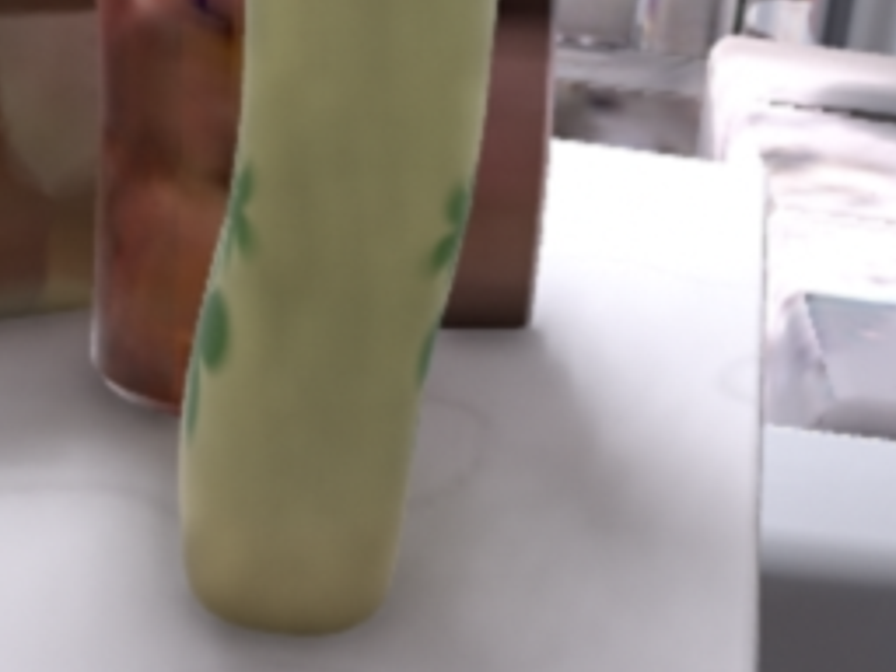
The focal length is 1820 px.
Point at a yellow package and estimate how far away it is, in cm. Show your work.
Location: (302, 299)
Edge pixels: (234, 163), (471, 185)
Apparent size = √((471 − 234)² + (185 − 163)²) = 238 px
Real size ≈ 4.9 cm
Depth = focal length × real size / apparent size = 1820 × 4.9 / 238 = 37.5 cm
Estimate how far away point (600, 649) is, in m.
0.425
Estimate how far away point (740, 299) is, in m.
0.707
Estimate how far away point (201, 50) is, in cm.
47.6
